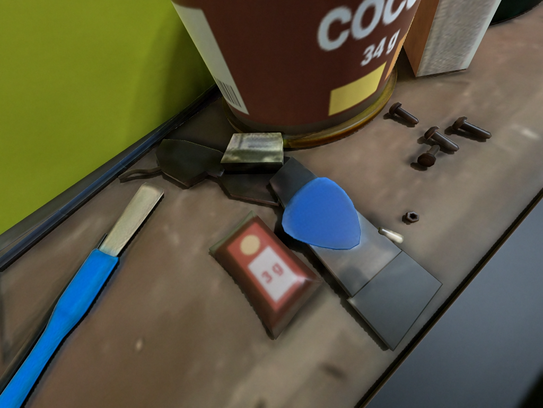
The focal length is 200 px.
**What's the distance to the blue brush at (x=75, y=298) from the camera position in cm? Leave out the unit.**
8.1

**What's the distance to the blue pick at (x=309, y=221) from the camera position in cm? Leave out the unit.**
7.5

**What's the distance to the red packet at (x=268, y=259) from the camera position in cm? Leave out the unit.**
7.1

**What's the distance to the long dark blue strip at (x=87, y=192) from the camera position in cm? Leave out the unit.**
11.3

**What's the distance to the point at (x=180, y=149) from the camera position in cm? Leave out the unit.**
11.1

